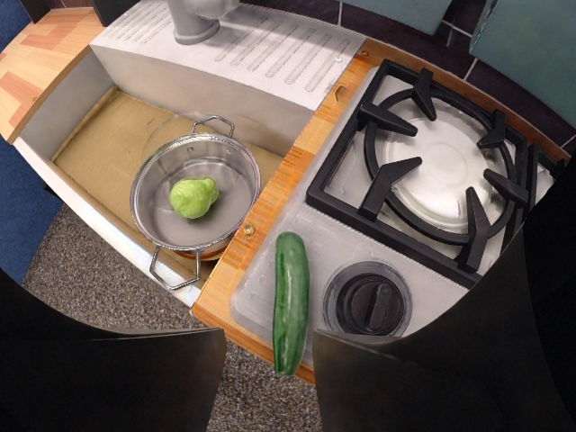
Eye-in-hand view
* **farther from camera (the stove knob @ [366, 292] vs point [215, 290]):** Point [215, 290].
* **dist the dark green vegetable @ [294, 274] to the stove knob @ [366, 292]:** 0.036 meters.
* **camera range to the dark green vegetable @ [294, 274]:** 0.130 meters.
